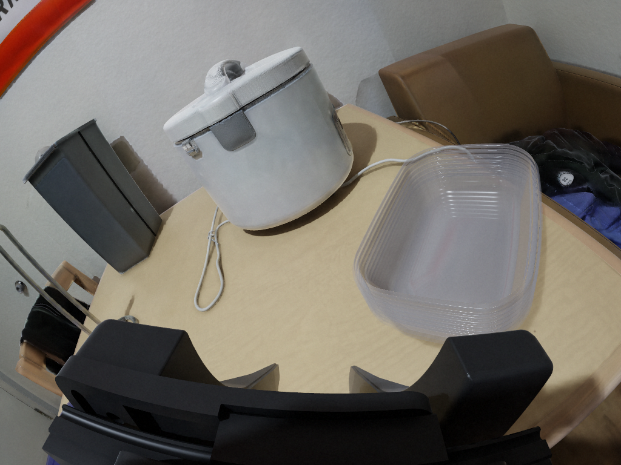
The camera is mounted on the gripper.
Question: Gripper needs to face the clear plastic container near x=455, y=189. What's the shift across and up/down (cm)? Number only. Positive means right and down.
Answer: +16, -3

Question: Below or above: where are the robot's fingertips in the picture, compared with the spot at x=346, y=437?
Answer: above

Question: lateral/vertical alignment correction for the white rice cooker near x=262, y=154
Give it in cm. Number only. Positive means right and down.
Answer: -8, -5

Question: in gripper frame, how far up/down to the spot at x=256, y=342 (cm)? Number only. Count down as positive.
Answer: +14

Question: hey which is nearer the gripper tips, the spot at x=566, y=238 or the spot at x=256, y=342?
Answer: spot at x=256, y=342

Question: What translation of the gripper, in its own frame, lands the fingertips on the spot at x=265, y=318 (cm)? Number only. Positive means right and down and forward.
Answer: -6, +13, +19

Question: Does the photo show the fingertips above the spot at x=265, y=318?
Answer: no

